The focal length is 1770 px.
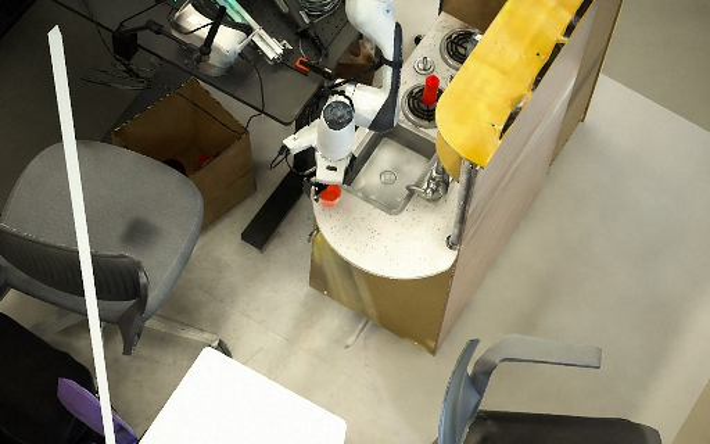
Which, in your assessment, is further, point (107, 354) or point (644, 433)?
point (107, 354)

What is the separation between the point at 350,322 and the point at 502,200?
1.970ft

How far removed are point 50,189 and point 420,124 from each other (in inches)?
36.76

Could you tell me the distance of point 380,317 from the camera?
4.73 m

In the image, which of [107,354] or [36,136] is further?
[36,136]

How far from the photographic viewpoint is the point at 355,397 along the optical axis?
466.7 cm

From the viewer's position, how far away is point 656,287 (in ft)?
16.05

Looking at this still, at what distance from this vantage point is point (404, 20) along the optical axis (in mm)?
5292

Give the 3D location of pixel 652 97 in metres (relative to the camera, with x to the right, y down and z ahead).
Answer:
(0.876, -0.366, 5.211)

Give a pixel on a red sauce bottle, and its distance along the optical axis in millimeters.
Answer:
(431, 82), 4371 millimeters

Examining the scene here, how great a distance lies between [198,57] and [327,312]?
41.04 inches

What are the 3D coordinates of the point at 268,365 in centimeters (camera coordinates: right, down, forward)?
(-23.0, 38.1, 469.6)

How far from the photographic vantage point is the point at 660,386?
4.74m

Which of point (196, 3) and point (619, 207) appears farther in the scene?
point (619, 207)

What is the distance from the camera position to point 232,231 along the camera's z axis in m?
4.89

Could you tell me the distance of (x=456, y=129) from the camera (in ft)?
12.91

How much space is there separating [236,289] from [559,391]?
0.91m

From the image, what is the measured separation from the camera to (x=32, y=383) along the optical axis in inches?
154.61
